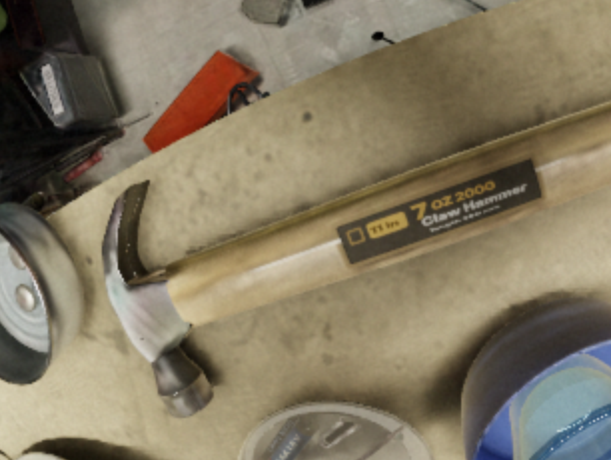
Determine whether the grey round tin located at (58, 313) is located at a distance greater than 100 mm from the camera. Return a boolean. true
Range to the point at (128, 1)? 1036 mm
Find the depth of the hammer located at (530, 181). 138 mm
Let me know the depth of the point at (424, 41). 153 mm
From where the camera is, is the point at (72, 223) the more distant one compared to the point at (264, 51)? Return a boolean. false
